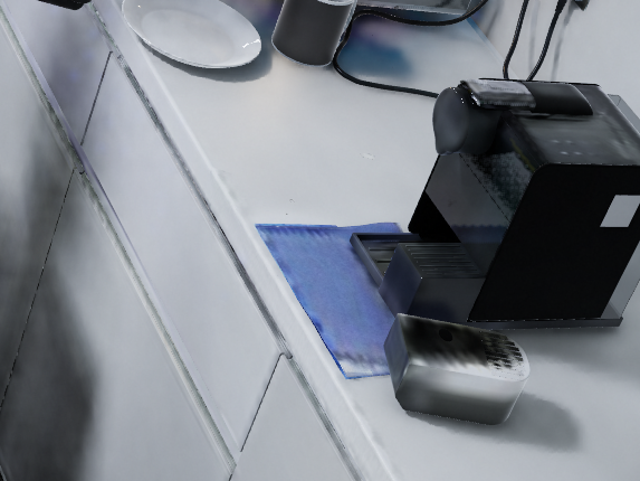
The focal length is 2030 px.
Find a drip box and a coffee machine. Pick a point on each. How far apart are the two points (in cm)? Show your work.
Drip box: at (412, 345), depth ≈ 217.0 cm
Coffee machine: at (586, 223), depth ≈ 230.3 cm
Difference across the image ≈ 24.4 cm
Depth difference = 230.3 − 217.0 = 13.3 cm
Total distance = √(difference across the image² + depth difference²) = √(24.4² + 13.3²) = 27.8 cm
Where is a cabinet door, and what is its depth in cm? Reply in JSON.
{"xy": [95, 404], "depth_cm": 274.7}
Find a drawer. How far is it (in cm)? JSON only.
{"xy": [177, 217], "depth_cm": 252.7}
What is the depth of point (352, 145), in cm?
259.2
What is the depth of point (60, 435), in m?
2.852
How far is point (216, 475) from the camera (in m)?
2.439
